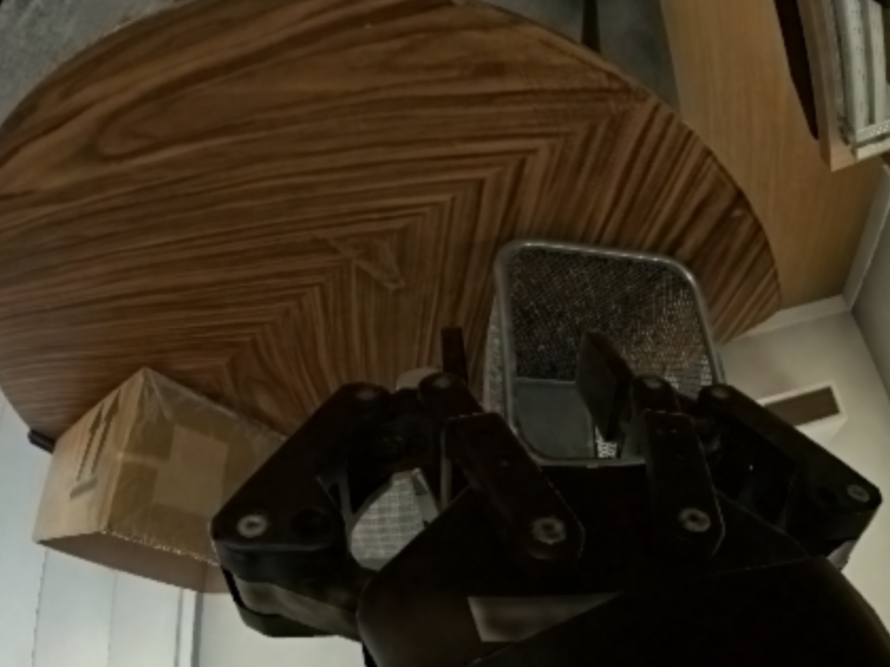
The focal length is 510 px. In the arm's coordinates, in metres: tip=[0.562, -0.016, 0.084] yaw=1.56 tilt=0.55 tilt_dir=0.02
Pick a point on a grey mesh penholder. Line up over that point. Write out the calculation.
Grey mesh penholder: pixel (547, 405)
Spot straight below the gripper: (502, 232)
Offset right in the image ~ 0.041 m
Offset up in the image ~ -0.116 m
Image right, in the arm's axes = (cos(yaw), sin(yaw)) = (cos(1.56), sin(1.56)) = (0.011, 1.000)
Image up, in the arm's axes = (-sin(yaw), cos(yaw)) = (-1.000, 0.011)
Move = offset right * image right + offset up * image up = 0.041 * (0.011, 1.000) + (-0.116) * (-1.000, 0.011) = (0.116, 0.040) m
New position = tip + move = (0.562, -0.016) + (0.116, 0.040) = (0.678, 0.024) m
Distance to move = sqrt(0.116**2 + 0.040**2) = 0.123 m
Already lined up (within 0.02 m)? 0.123 >= 0.02, so no
